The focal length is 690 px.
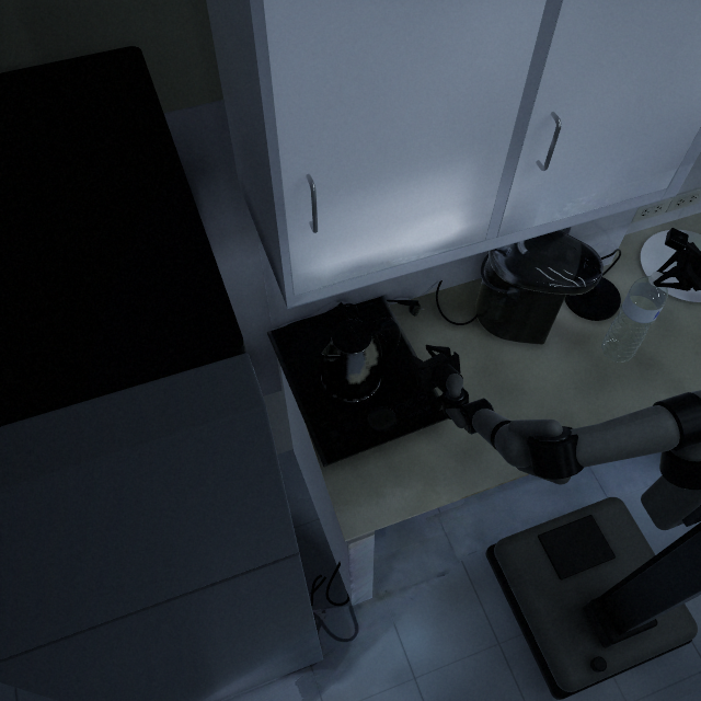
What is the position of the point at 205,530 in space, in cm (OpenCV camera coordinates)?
(-20.5, 25.5, 98.1)

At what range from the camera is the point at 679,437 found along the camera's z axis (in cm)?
115.8

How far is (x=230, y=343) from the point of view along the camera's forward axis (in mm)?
802

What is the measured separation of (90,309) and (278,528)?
1.500ft

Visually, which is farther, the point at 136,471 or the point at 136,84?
the point at 136,84

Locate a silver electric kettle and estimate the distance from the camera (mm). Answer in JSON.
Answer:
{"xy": [349, 367], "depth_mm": 1641}

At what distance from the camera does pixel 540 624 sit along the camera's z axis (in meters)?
2.087

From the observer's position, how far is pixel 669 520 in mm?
1505

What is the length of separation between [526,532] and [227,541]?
1440 millimetres

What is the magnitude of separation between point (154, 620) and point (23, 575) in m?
0.404

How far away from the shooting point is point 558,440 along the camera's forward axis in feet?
3.809

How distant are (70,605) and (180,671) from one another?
2.308 feet

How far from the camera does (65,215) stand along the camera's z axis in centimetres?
90.6

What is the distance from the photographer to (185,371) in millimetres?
782

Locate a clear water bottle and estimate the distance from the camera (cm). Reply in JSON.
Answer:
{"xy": [620, 335], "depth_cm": 179.9}

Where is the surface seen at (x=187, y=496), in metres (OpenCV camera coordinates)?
(-0.204, 0.183, 0.871)

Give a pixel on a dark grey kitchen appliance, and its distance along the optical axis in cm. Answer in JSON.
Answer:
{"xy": [513, 305], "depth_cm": 180.0}

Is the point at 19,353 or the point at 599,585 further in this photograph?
the point at 599,585

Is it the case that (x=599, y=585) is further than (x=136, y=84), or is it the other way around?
(x=599, y=585)

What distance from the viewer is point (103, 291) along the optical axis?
2.758 feet
